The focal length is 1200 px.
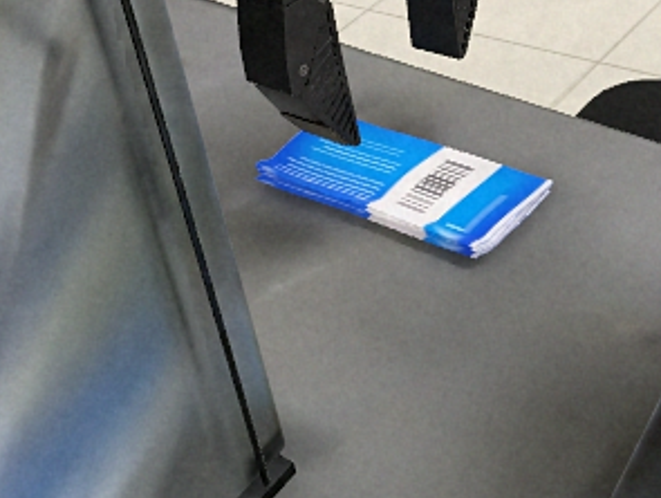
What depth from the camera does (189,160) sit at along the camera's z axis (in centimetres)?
34.2

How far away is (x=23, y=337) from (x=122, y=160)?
53mm

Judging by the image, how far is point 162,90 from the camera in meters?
0.325

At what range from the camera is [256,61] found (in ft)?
1.470

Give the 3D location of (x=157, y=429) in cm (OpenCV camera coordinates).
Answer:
(-5.3, 5.5, 36.6)

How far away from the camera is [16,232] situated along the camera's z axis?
300 mm

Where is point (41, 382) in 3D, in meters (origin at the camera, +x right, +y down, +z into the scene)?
(-0.078, 0.036, 0.322)

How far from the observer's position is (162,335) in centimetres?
35.5

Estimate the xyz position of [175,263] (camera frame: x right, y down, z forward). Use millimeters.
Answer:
(-45, 4, 350)

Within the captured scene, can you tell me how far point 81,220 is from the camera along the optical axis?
0.316 metres

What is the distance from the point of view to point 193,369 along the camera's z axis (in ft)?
1.218

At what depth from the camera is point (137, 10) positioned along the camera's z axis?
0.310 m

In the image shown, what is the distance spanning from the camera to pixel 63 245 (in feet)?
1.029
